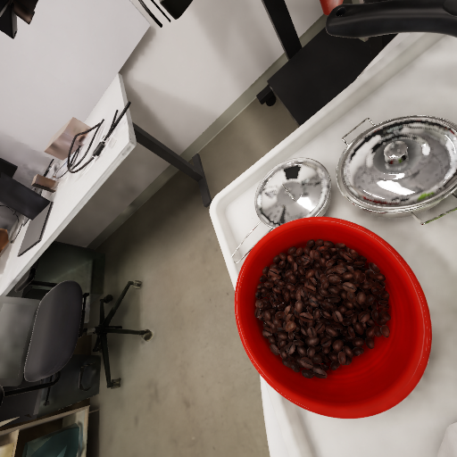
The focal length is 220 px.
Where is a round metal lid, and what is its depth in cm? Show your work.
Location: (279, 188)
Opposite edges: (254, 201), (331, 180)
Apparent span = sqrt((331 - 254)**2 + (201 - 180)**2) = 80 px
Real span ~ 9.8 cm
Depth = focal length * real span / apparent span = 220 * 9.8 / 80 = 26.9 cm
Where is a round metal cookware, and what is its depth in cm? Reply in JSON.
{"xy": [378, 176], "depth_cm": 20.0}
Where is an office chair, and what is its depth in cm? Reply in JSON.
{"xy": [34, 353], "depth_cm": 122.0}
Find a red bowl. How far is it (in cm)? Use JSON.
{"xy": [364, 394], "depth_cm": 16.1}
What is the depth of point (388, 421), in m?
0.18
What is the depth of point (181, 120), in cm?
156.1
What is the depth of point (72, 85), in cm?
120.6
